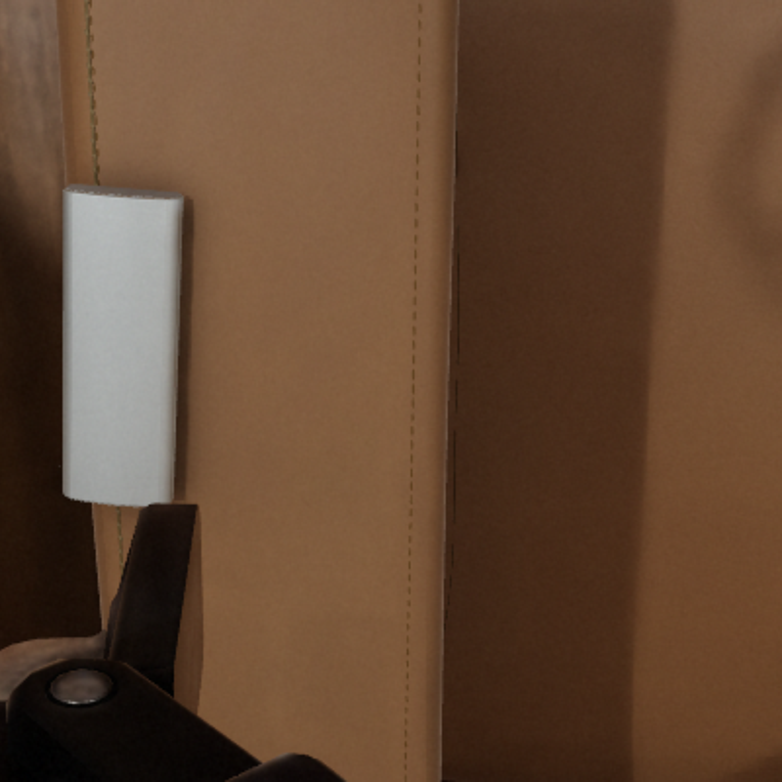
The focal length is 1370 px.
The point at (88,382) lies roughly 23.2 cm from the fingertips.
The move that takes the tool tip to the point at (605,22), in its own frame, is 9.3 cm to the right, 2.9 cm up and 43.8 cm forward.
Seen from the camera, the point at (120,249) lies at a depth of 36.7 cm.
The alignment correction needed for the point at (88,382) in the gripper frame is 9.2 cm to the left and 5.0 cm down.
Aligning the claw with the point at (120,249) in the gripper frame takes 8.1 cm to the left and 1.2 cm down.
